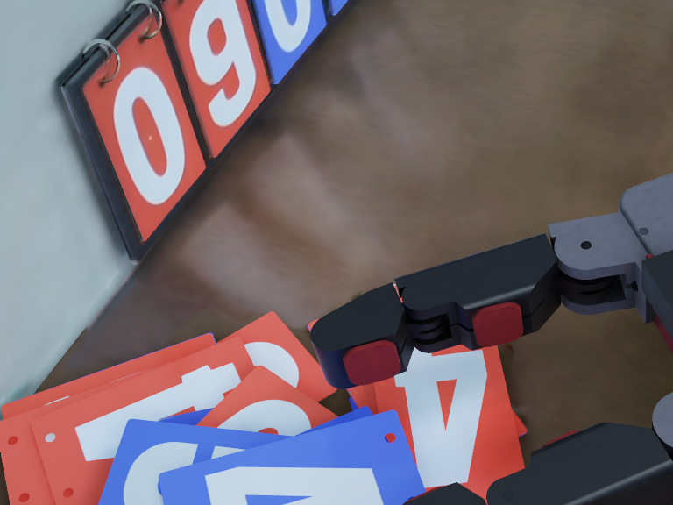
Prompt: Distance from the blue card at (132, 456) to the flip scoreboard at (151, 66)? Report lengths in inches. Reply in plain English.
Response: Best guess: 10.0 inches.

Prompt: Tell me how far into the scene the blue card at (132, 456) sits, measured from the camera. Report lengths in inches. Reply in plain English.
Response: Somewhere near 26.6 inches.

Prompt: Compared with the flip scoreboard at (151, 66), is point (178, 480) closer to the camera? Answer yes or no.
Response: yes

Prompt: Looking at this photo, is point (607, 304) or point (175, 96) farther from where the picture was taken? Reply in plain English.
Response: Point (175, 96), I'd say.

